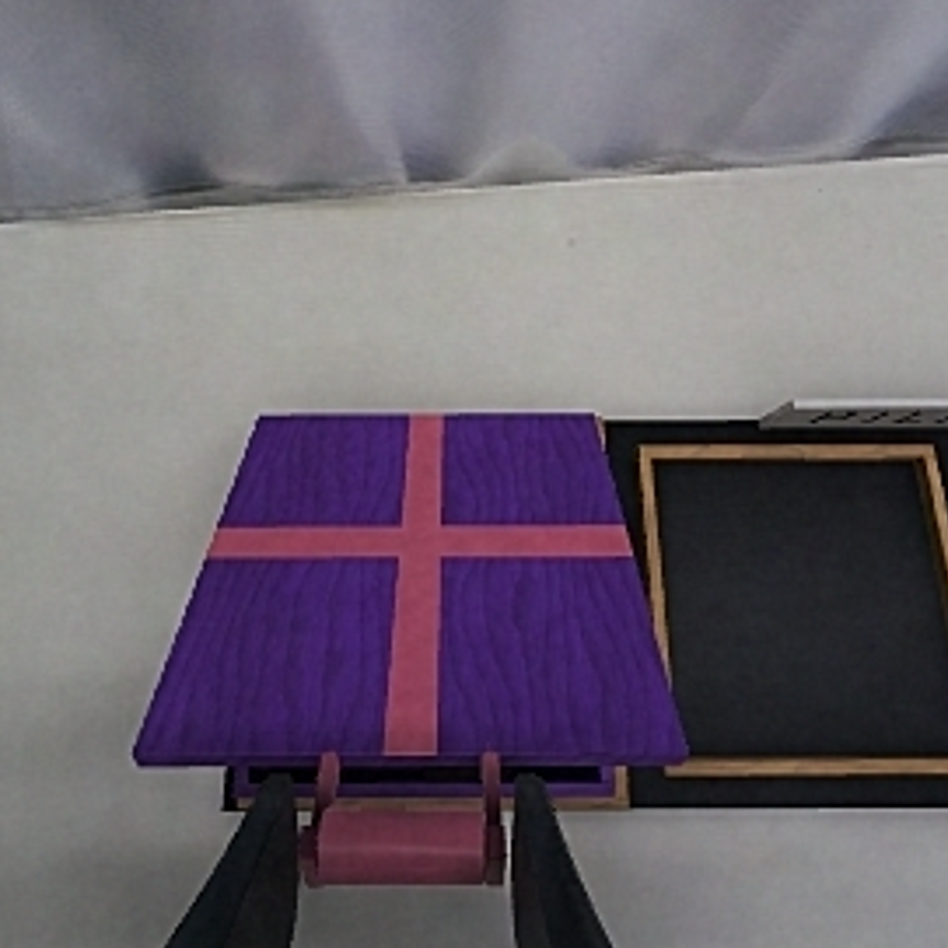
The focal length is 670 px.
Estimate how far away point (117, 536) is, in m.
0.231
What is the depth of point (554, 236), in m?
0.264
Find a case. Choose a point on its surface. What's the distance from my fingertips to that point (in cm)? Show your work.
Where the fingertips would meet: at (406, 820), depth ≈ 11.6 cm
Case: at (508, 652), depth ≈ 14.2 cm
Forward = object depth − fingertip depth = 14.2 − 11.6 = 2.6 cm
Right of the fingertips ≈ 2.0 cm
Down from the fingertips ≈ -1.9 cm
Total distance = √(forward² + right² + down²) = √(2.6² + 2.0² + (-1.9)²) = 3.8 cm
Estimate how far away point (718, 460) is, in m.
0.233
